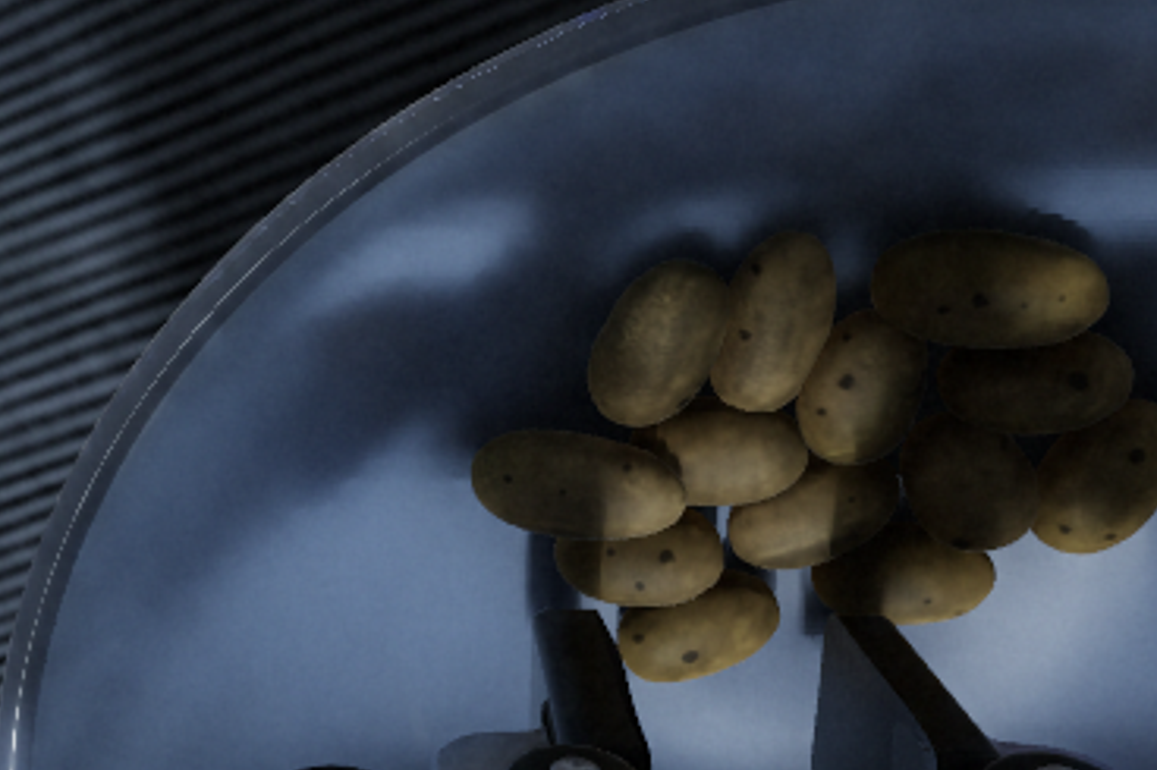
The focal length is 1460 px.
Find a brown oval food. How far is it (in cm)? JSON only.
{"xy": [690, 300], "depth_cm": 15.2}
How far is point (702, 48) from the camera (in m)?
0.118
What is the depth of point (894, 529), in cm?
16.7
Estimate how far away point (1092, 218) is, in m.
0.147
